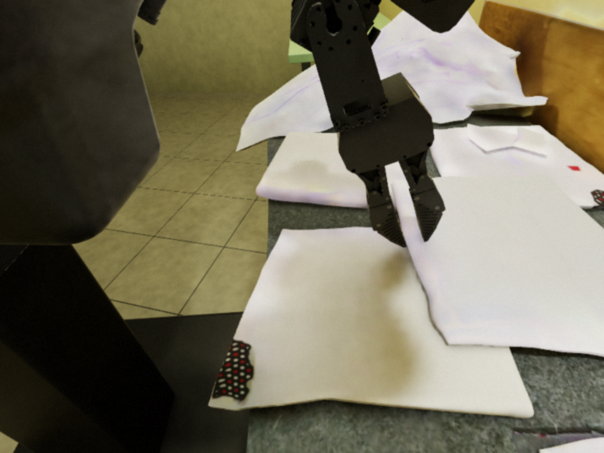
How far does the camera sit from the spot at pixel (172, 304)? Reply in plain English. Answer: Roughly 136.5 centimetres from the viewpoint.
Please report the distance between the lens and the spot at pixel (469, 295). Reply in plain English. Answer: 34.1 centimetres.
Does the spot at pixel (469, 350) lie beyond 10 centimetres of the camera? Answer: Yes.
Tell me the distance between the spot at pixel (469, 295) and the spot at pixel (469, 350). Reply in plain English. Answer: About 5.6 centimetres.
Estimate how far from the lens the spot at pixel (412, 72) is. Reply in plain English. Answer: It's about 72.8 centimetres away.
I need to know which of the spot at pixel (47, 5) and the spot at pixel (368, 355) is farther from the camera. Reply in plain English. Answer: I think the spot at pixel (368, 355).
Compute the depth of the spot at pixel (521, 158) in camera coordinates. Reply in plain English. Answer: The depth is 57.1 centimetres.
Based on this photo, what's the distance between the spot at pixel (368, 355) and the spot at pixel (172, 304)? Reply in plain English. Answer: It's about 121.7 centimetres.
